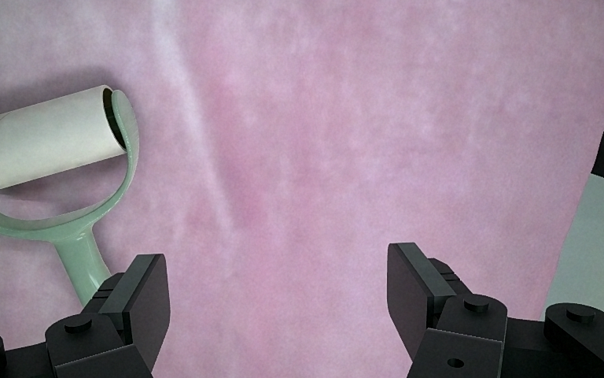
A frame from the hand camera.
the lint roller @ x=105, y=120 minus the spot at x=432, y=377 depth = 236 mm
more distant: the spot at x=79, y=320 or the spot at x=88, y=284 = the spot at x=88, y=284
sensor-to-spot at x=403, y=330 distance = 137 mm
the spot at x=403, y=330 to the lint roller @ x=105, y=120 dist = 238 mm
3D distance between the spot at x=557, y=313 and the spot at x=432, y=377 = 42 mm
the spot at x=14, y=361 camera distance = 101 mm
